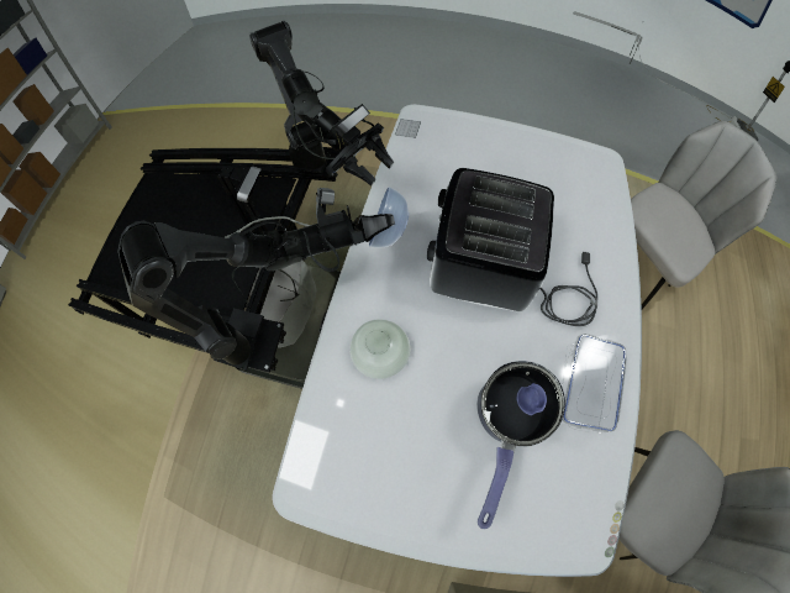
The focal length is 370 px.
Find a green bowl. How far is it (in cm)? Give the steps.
Position in the image: (383, 352)
Opposite edges: (358, 370), (401, 328)
Span in pixels = √((401 − 358)² + (370 − 328)²) = 60 px
Actual span ≈ 12.5 cm
Depth = focal length × actual span ÷ span in pixels = 370 × 12.5 ÷ 60 = 77.1 cm
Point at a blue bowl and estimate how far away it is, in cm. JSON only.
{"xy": [393, 197], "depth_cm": 69.8}
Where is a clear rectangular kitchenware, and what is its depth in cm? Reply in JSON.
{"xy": [595, 357], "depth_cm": 68.9}
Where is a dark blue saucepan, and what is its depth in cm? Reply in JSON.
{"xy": [506, 447], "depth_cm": 62.6}
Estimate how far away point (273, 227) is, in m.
1.008
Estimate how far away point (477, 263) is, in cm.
68.3
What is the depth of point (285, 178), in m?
1.087
